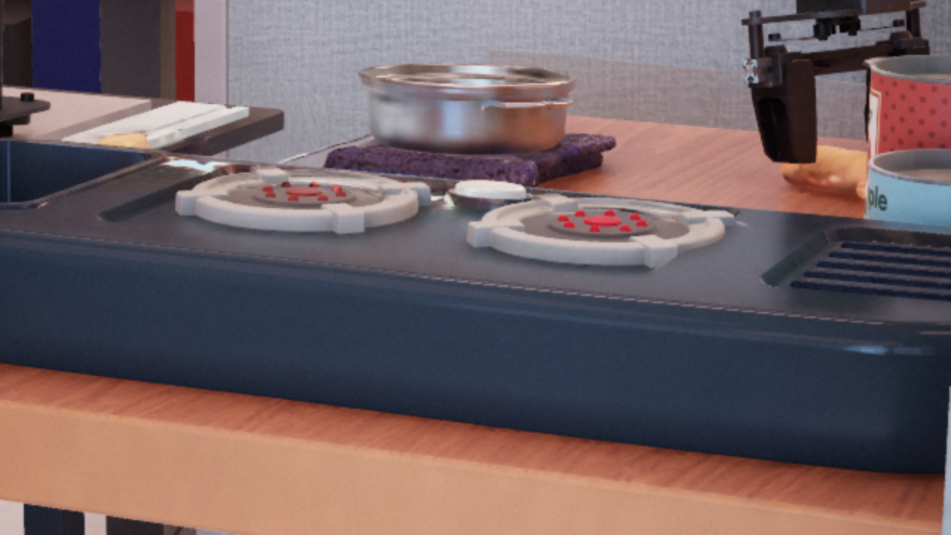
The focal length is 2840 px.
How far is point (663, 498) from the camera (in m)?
0.828
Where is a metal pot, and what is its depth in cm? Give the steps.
Position in the image: (442, 106)
Edge pixels: (368, 109), (567, 109)
Apparent span = 567 − 368 = 199 px
Real span ≈ 8.9 cm
Distance = focal length × real span ÷ apparent span = 2840 × 8.9 ÷ 199 = 127.0 cm
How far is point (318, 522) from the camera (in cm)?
87.2
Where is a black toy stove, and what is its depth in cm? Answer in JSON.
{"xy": [547, 269], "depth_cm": 89.8}
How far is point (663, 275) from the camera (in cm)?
89.3
